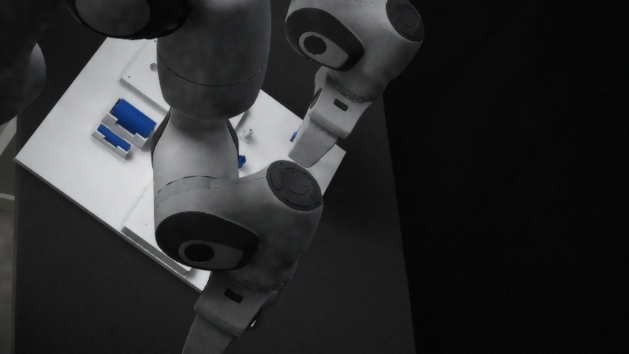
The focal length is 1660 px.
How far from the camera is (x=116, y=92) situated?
2320mm

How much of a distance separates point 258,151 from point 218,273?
21.72 inches

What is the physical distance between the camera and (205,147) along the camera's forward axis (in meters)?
1.83

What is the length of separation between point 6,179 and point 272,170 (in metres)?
1.51

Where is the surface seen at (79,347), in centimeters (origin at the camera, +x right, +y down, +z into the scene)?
(-29.3, 21.2, 206.6)

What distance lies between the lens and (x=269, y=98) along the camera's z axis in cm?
246.7

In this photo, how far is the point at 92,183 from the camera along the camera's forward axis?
7.249 ft

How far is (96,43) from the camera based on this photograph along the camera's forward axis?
2.36 metres

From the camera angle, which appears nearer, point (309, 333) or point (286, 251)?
point (286, 251)

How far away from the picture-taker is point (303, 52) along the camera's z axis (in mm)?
2227

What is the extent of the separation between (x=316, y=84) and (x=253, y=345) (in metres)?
0.37

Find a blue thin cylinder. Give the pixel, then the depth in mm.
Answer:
(113,138), 2251 mm

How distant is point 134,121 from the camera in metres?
2.27

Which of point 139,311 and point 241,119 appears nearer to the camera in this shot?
point 139,311

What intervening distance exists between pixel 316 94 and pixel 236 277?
49.3cm

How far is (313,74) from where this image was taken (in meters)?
2.56

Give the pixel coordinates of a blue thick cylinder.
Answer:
(140, 126)

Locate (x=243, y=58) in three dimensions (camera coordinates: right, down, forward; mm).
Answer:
(-67, -113, 1581)

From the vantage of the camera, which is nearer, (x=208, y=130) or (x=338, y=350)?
(x=208, y=130)
